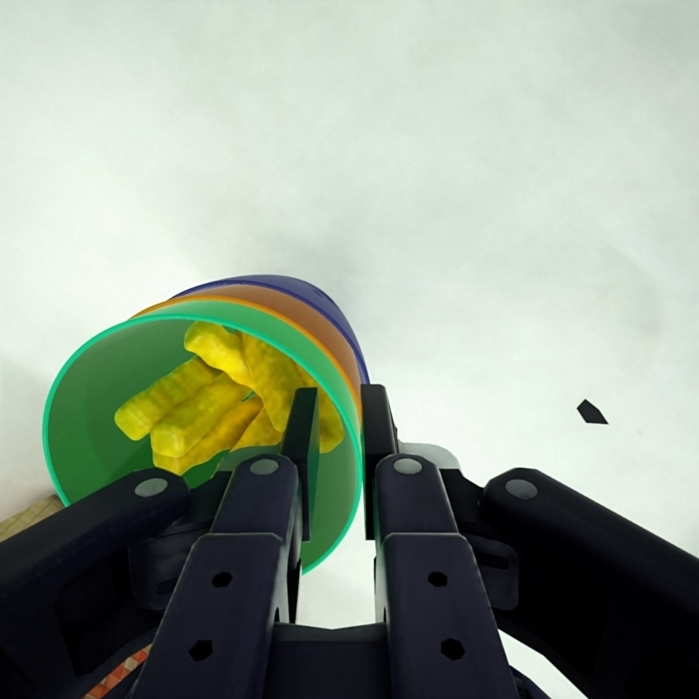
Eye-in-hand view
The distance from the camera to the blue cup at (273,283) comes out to 14 centimeters.
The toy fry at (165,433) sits 14 centimeters from the camera.
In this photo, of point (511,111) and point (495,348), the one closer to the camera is point (511,111).
